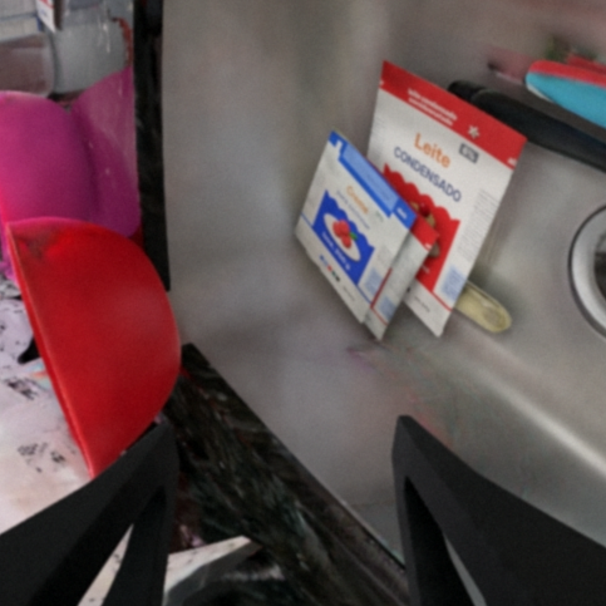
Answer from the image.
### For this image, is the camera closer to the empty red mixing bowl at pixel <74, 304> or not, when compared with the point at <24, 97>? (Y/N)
Y

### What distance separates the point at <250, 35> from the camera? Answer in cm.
Somewhere near 30.7 centimetres.

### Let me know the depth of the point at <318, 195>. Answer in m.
Depth: 0.380 metres.

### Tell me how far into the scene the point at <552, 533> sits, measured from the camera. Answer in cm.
The depth is 5.6 centimetres.

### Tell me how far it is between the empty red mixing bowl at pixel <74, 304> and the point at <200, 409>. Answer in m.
Straight line: 0.147 metres.

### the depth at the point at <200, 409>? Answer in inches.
The camera is 14.8 inches from the point at <200, 409>.

